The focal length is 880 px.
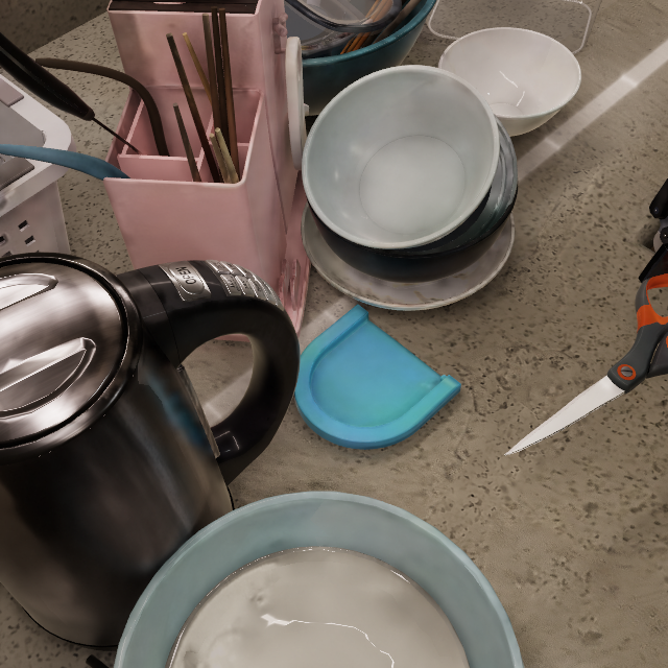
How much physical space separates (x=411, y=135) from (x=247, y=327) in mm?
306

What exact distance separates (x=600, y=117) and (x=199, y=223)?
17.52 inches

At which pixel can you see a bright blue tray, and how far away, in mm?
[385,394], 672 mm

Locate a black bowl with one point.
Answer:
(452,264)

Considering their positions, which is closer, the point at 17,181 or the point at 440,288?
the point at 17,181

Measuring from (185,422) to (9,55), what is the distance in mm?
222

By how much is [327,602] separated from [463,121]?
377 millimetres

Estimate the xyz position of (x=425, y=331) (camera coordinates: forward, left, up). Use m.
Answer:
(0.708, -0.074, 0.002)

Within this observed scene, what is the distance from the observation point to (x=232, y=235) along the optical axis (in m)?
0.611

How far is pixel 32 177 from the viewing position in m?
0.644

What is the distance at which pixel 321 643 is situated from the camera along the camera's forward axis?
0.542 m

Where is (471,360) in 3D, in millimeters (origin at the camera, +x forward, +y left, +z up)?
(689, -108, -21)

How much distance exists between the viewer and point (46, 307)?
1.394 feet

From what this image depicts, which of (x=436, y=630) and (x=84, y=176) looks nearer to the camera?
(x=436, y=630)

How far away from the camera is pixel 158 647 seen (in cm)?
50.3

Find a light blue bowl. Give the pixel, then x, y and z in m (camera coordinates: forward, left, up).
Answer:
(313, 526), at (0.538, 0.012, -0.118)

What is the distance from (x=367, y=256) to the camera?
661 millimetres

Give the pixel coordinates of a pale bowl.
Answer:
[381,191]

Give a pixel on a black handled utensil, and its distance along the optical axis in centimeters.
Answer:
[65,100], 52.9 centimeters

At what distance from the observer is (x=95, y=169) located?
575 millimetres

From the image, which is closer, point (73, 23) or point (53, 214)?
point (53, 214)

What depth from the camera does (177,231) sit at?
2.015 feet
